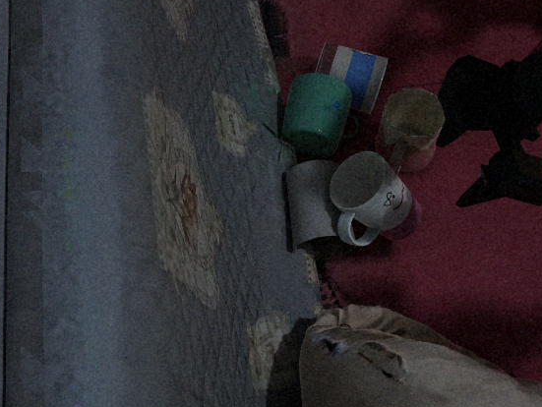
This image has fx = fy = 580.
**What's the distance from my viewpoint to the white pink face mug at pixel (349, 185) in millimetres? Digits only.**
738

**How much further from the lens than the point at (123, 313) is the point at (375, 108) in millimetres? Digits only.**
505

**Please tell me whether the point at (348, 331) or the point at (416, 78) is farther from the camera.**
point at (416, 78)

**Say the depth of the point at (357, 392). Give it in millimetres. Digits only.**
513

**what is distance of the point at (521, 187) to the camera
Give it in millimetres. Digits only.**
540

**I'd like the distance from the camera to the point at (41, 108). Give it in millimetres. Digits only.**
417

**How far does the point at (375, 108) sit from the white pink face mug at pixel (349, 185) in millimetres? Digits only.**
200

